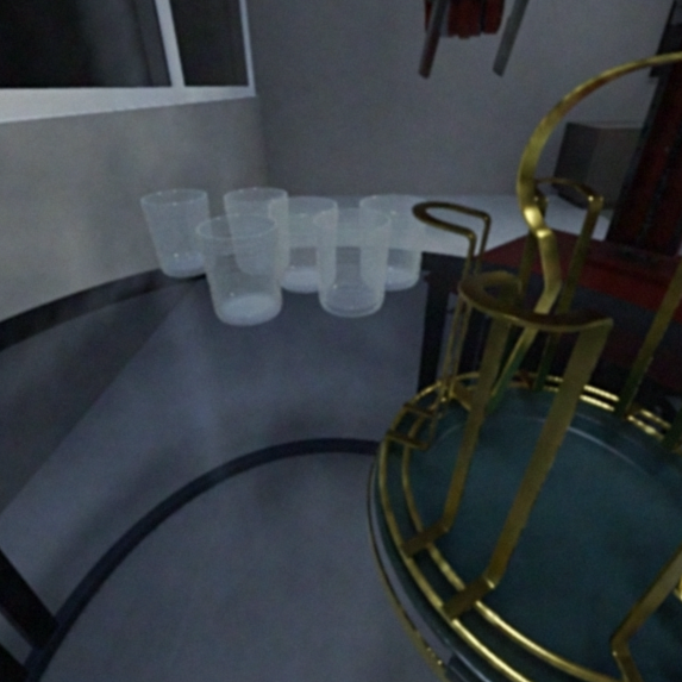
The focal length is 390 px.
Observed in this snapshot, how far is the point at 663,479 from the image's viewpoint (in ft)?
0.77

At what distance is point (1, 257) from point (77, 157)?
1.005 feet

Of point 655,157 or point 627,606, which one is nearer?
point 627,606

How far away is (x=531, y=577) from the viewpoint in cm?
19.7

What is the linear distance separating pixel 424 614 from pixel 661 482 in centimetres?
16.4

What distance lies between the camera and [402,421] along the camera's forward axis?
0.862 feet

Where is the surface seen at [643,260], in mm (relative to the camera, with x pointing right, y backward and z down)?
(711, -917, -207)

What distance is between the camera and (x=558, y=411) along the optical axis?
119 millimetres

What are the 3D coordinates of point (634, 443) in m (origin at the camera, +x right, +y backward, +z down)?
(0.180, -0.249, 0.058)

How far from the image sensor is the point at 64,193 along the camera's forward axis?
2.612 ft

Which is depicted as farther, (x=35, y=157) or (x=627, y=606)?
(x=35, y=157)

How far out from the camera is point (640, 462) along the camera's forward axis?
246mm

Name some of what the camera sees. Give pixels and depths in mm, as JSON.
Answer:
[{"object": "gold cup rack", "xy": [618, 581], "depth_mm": 195}, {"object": "clear drinking glass", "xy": [363, 279], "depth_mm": 385}]

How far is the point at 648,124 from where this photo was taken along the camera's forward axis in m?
0.78

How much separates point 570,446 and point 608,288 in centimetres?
74.0

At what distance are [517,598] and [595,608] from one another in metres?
0.03

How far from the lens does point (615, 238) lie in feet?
3.02

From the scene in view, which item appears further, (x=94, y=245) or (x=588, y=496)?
(x=94, y=245)
